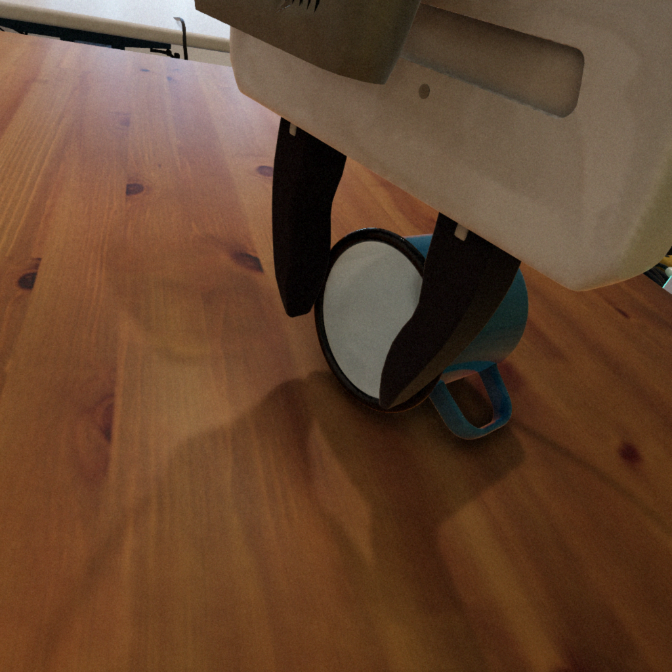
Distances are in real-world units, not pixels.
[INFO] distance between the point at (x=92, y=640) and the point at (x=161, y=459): 74 mm
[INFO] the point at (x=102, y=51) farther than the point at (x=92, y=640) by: 656 mm
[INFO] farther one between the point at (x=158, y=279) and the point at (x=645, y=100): The point at (x=158, y=279)
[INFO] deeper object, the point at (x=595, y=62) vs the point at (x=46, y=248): The point at (x=46, y=248)
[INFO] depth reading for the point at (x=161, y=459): 226 mm
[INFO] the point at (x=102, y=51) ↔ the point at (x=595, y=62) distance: 899 mm
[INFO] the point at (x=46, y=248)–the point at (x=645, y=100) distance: 339 mm
